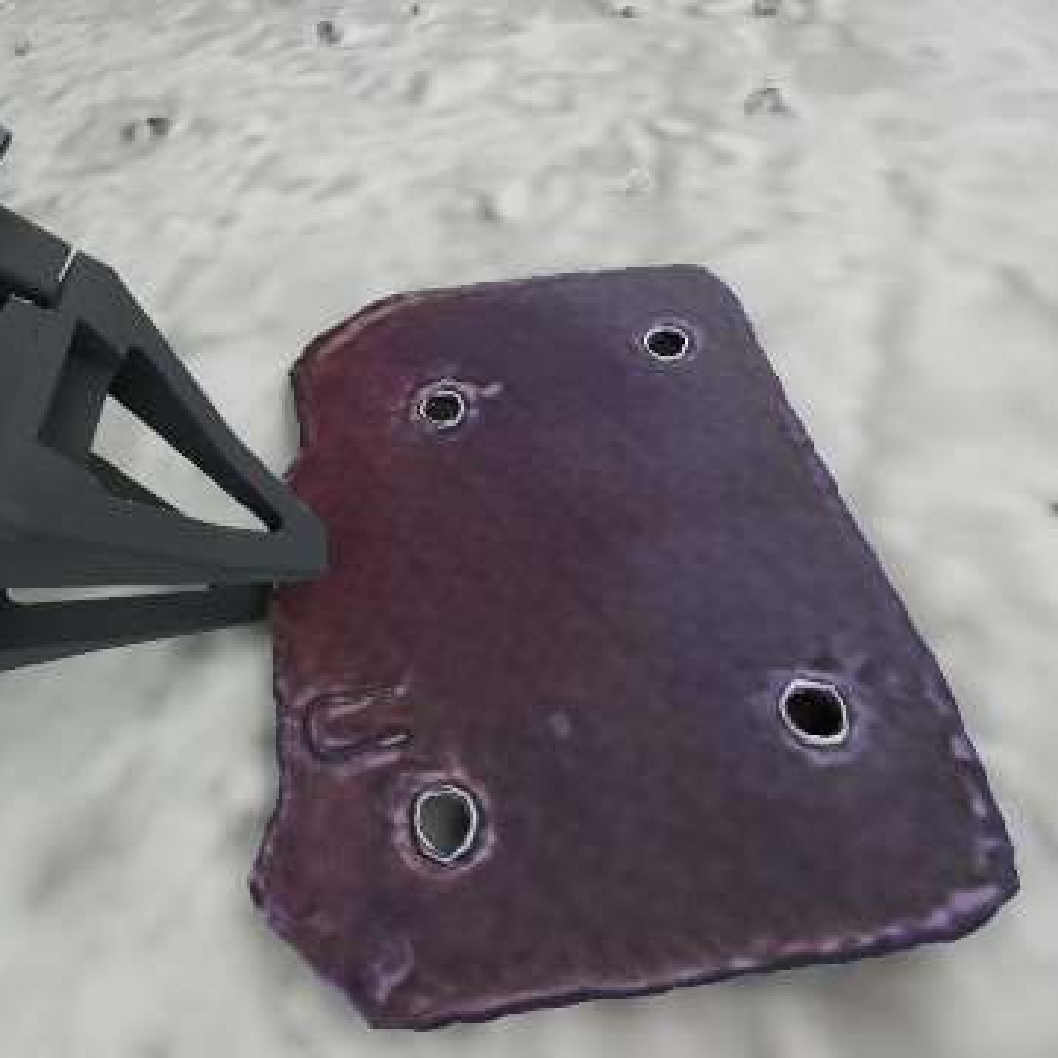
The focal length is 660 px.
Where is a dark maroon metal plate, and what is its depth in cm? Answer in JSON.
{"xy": [601, 730], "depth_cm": 14.5}
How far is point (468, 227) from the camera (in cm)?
26.5
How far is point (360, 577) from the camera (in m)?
0.171
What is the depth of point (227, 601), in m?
0.169
